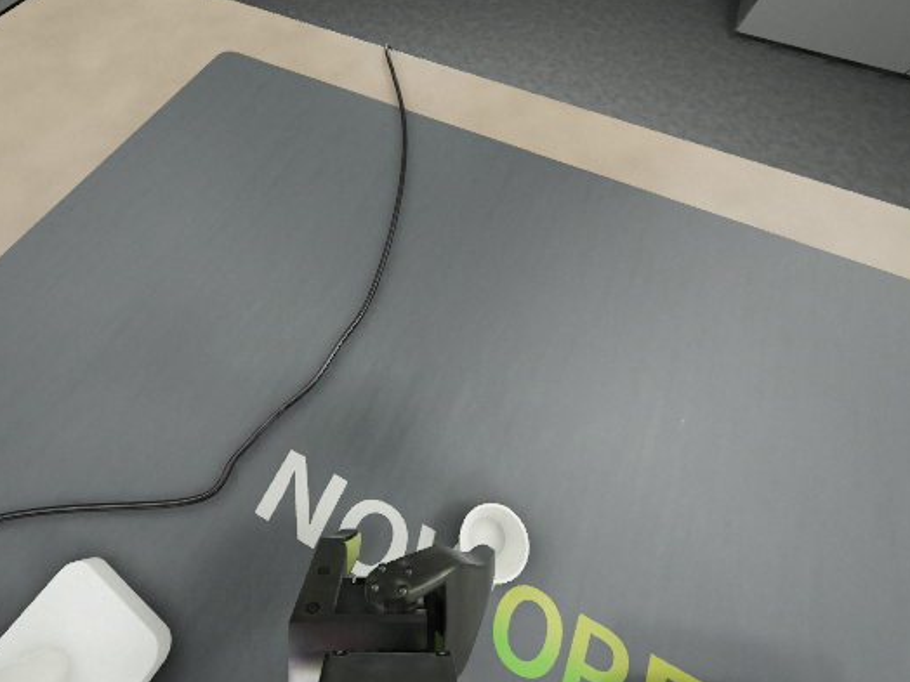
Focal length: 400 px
The picture puts the black cable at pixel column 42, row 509 at a depth of 9.3 inches.
In the wrist camera image, pointing straight at pixel column 693, row 205 requires the gripper to move up.
The gripper is lined up with pixel column 870, row 653 once it moves 9.9 inches to the right and 3.2 inches down.
The side-to-side move that centers the gripper on the black cable is 8.2 inches to the left.
The left/right displacement of pixel column 693, row 205 relative to the tool tip is 9.9 inches to the right.
